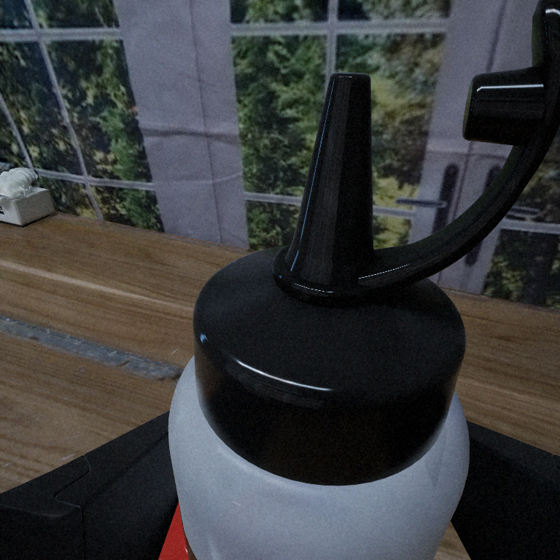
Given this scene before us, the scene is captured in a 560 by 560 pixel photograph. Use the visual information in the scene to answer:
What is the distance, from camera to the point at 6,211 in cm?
63.8

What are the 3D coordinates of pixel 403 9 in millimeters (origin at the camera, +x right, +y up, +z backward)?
(125, 274, -395)

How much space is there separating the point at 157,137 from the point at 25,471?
0.434 metres

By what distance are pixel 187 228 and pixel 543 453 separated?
60.2cm

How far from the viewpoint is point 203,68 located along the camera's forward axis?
0.482 m

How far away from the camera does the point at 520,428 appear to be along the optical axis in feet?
1.110

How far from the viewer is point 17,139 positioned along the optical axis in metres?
0.657

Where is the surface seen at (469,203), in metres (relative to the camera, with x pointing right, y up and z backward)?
(0.227, 0.092, -0.465)

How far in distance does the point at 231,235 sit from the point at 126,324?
0.745ft

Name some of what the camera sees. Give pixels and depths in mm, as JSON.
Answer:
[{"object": "white tissues", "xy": [20, 181], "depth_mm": 645}]

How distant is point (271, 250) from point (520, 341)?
1.484 ft

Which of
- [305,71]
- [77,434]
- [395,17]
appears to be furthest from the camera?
[305,71]

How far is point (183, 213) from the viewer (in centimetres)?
61.3

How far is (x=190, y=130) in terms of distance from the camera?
1.747 ft

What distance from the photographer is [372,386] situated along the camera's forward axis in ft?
0.167

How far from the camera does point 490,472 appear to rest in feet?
0.244

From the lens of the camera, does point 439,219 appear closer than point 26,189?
Yes

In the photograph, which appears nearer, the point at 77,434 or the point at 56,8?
the point at 77,434
